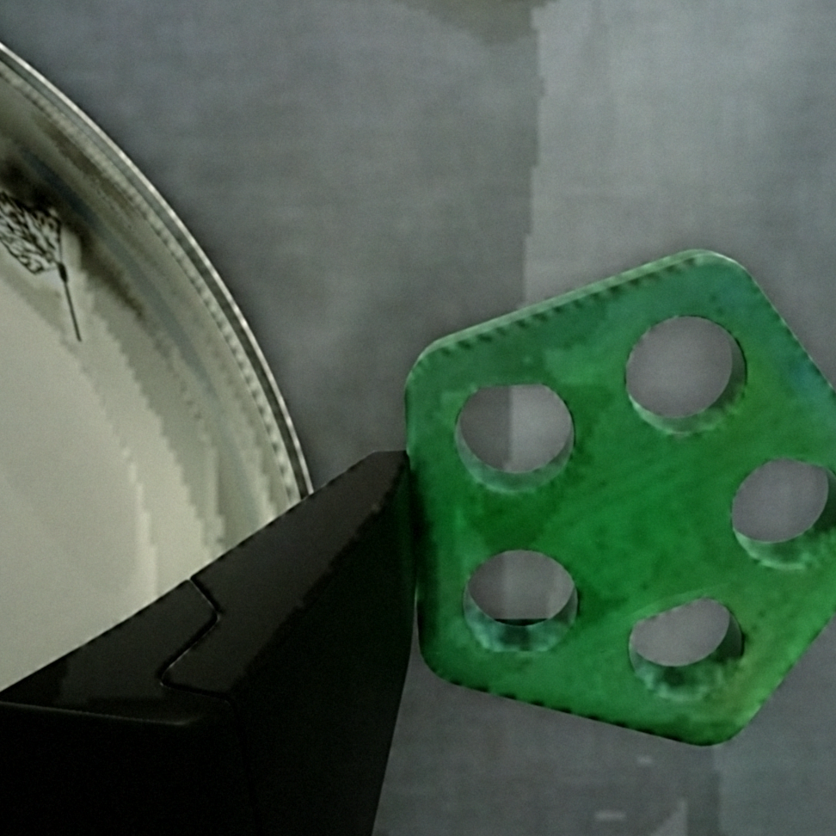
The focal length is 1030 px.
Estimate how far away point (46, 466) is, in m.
0.152
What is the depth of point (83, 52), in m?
0.146
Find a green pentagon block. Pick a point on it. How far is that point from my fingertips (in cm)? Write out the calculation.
Where the fingertips would meet: at (639, 488), depth ~ 11.1 cm
Green pentagon block: at (587, 504), depth ~ 10.6 cm
Ahead = object depth - fingertip depth = 10.6 - 11.1 = -0.5 cm
Right of the fingertips ~ -0.6 cm
Down from the fingertips ~ 0.1 cm
Distance = sqrt(ahead**2 + right**2 + down**2) = sqrt((-0.5)**2 + (-0.6)**2 + 0.1**2) = 0.8 cm
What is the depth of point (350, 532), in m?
0.084
